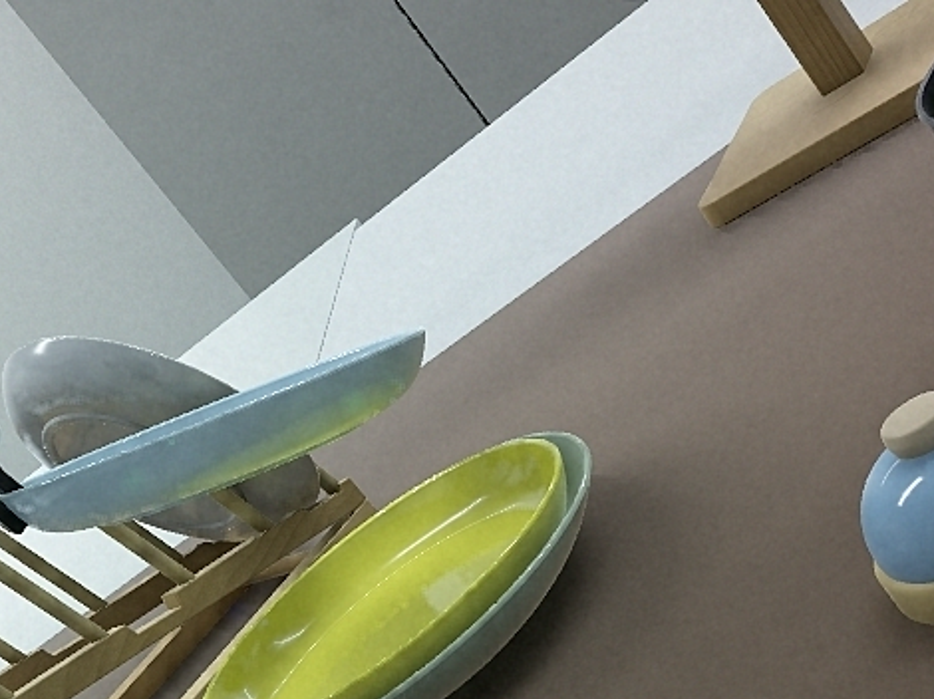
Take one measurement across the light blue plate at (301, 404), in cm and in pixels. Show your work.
True span ≈ 15.9 cm
Edge pixels: (26, 522), (420, 364)
Apparent span = √((420 - 26)² + (522 - 364)²) = 424 px
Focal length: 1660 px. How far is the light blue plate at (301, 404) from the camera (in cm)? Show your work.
Depth = focal length × true span / apparent span = 1660 × 15.9 / 424 = 62.2 cm
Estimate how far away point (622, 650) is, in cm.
56.0
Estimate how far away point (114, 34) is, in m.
2.453
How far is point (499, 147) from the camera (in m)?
1.582
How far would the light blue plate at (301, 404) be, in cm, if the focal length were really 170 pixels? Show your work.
Depth = focal length × true span / apparent span = 170 × 15.9 / 424 = 6.4 cm
